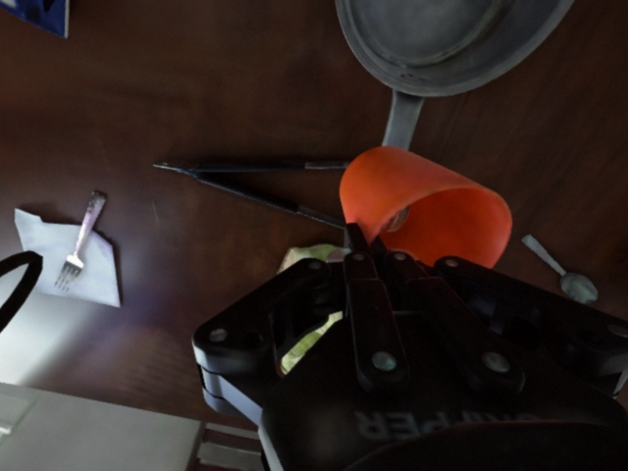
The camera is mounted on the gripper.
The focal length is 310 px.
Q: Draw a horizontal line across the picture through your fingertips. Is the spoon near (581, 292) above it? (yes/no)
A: No
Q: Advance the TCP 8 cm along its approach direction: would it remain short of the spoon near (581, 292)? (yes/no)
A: Yes
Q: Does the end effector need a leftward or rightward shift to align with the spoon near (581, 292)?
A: Right
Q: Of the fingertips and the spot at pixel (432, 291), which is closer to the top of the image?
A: The fingertips
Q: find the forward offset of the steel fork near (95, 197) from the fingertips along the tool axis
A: 23.7 cm
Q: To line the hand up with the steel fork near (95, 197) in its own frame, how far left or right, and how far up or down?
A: 30.0 cm to the left; 5.8 cm down
